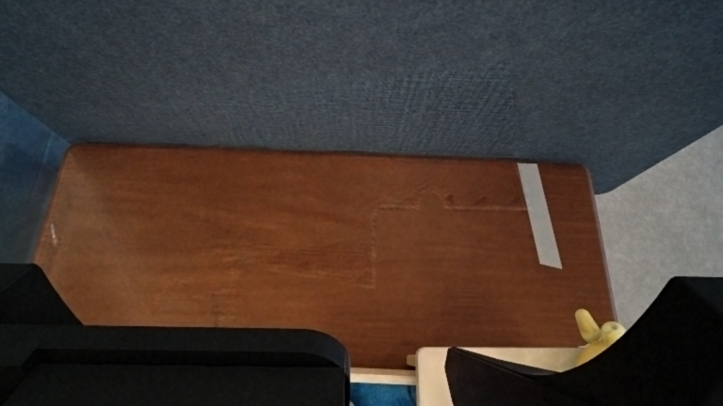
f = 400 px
(1) Tell me the sideways distance I'd have to cover to line up with the surface at (576,342).
Solution: Right 8.5 inches.
(2) Tell me the sideways distance I'd have to cover to line up with the surface at (686,96).
Solution: Right 11.5 inches.
(3) Tell me the sideways distance I'd have to cover to line up with the surface at (412,6).
Solution: Right 1.6 inches.
(4) in gripper-cam coordinates, is the surface at (412,6) an up move or a down move?
Solution: Up.
(5) Give the vertical distance between the gripper's pointing direction and the surface at (686,96) in the hand-mounted camera view.
Solution: Up 1.6 inches.
